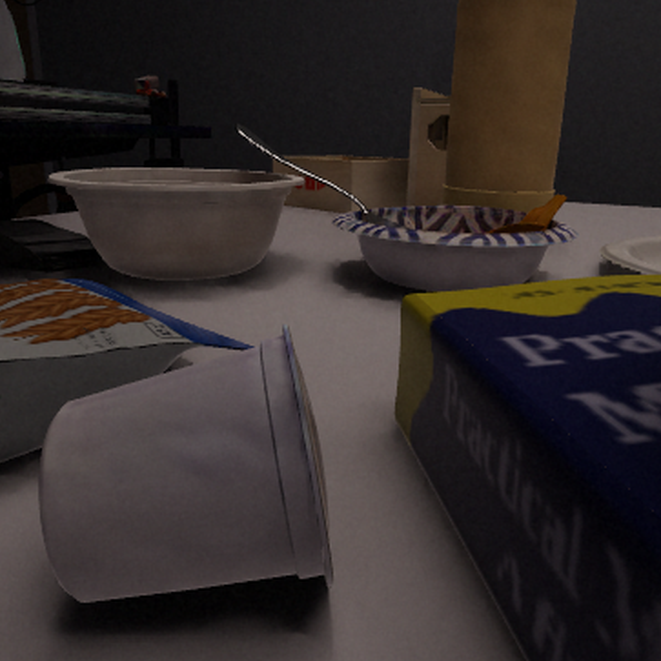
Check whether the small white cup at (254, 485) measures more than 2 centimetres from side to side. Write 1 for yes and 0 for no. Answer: 1
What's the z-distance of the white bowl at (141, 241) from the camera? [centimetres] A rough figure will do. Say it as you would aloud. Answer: Thirty-two centimetres
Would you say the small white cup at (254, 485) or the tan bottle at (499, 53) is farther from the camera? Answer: The tan bottle
